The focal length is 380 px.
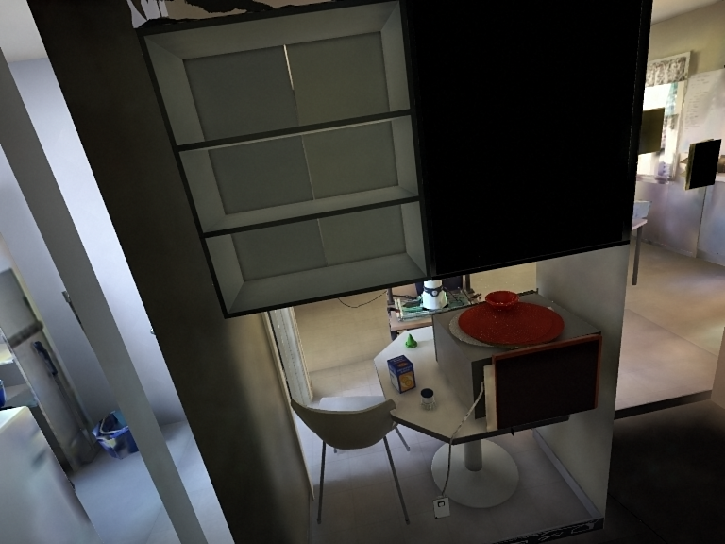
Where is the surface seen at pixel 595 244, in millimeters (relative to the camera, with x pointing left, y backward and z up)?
(-795, -1293, 95)

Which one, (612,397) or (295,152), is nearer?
(295,152)

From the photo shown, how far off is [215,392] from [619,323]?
143.1 cm

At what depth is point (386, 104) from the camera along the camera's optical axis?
1353 millimetres

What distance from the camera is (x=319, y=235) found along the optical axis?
148.2cm

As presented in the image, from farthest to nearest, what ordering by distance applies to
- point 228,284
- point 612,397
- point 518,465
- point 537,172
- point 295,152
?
point 518,465, point 612,397, point 295,152, point 228,284, point 537,172

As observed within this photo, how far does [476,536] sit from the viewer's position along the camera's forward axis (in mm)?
1832

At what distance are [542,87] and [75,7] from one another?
3.720 ft

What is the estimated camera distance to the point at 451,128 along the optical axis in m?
1.114

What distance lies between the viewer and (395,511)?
2017mm

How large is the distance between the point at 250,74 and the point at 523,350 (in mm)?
1371

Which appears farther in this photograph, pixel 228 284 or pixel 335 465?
pixel 335 465

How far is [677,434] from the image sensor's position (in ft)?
7.203

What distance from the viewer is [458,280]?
2.705m

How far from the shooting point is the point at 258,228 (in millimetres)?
1143

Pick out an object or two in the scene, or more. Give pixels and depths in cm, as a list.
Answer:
- rectangular slab (512,397): 146.3 cm
- blue food box (398,379): 177.4 cm
- red bowl (507,297): 179.9 cm
- round red place mat (528,317): 165.3 cm

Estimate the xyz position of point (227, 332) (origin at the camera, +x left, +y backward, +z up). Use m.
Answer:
(0.440, -1.230, -0.198)

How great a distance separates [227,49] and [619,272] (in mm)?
1546
